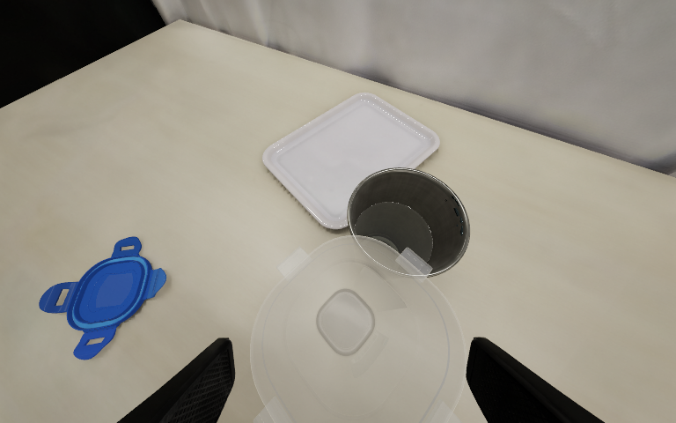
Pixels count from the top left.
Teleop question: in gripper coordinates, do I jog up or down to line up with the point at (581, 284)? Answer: down
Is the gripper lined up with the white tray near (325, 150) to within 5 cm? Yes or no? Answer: no
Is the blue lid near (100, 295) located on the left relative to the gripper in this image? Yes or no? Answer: yes
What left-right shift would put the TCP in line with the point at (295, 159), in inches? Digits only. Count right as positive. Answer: -3.0
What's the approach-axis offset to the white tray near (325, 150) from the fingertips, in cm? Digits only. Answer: 28.3
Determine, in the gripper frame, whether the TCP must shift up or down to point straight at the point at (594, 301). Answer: down
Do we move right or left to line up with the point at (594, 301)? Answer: right
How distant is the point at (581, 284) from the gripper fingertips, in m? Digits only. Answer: 0.331
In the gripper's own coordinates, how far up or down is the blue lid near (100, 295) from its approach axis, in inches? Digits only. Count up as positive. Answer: -2.7
